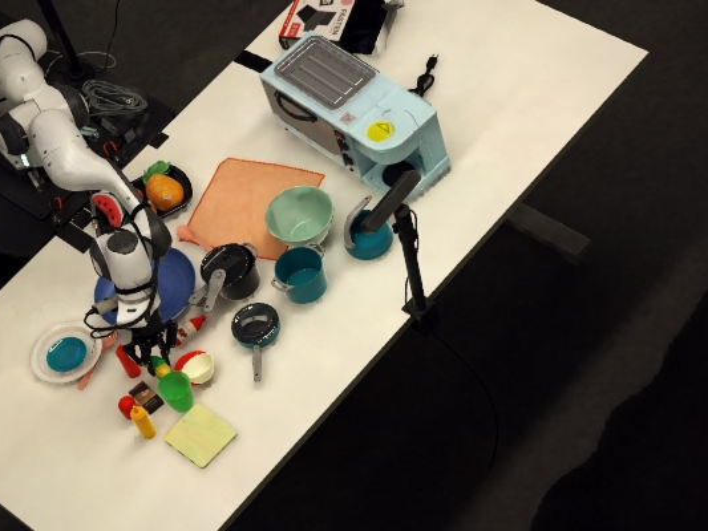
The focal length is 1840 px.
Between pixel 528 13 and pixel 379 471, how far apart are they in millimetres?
1257

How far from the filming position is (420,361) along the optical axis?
505.7cm

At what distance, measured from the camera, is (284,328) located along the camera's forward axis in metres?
4.249

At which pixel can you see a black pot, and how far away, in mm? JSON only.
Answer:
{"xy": [246, 290], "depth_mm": 4289}

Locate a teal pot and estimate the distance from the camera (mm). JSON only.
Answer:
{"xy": [302, 264], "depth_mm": 4326}

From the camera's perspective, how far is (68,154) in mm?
4092

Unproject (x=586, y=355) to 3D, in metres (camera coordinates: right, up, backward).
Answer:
(0.625, -0.241, -4.964)

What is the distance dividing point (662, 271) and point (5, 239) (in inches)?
70.10

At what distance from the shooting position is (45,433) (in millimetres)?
4206

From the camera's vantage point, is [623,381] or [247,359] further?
[623,381]

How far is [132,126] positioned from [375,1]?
2.306 feet

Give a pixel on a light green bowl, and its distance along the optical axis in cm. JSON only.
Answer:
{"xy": [296, 211], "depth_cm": 441.1}

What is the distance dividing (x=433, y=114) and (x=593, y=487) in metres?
1.108

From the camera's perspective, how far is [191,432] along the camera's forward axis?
13.509ft

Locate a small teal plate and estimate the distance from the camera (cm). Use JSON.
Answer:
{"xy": [59, 355], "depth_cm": 432.6}

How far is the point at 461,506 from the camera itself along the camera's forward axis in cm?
476.4

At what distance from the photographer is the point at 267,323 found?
13.874 ft

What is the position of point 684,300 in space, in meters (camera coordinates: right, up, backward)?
(0.897, -0.095, -5.006)

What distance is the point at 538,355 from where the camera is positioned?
4.994m

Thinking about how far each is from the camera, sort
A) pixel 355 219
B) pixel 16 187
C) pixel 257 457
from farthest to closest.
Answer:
pixel 16 187
pixel 355 219
pixel 257 457

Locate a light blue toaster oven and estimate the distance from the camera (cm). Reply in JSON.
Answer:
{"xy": [385, 110], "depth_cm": 430.4}

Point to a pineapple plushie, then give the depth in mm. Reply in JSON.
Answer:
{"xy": [156, 178], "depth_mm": 4500}

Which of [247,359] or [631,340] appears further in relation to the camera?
[631,340]
